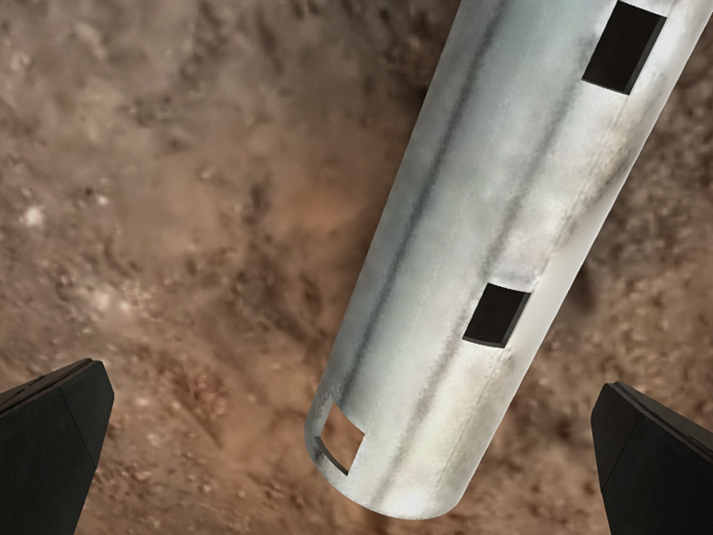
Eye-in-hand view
Query: camera to pixel 404,232 distance pls
[cm]
Result: ~23.4 cm
Query: I need to know if pixel 48,437 is closer than 7 cm to the camera. Reply YES or NO.
Result: NO
Query: Which is the more faraway one, pixel 513,203 or pixel 358,471?
Result: pixel 358,471
Query: Pick the farther one: pixel 626,59 or pixel 507,156.
Result: pixel 626,59
Query: What's the depth of pixel 442,436 in this frame, in cm?
Result: ~25.1 cm
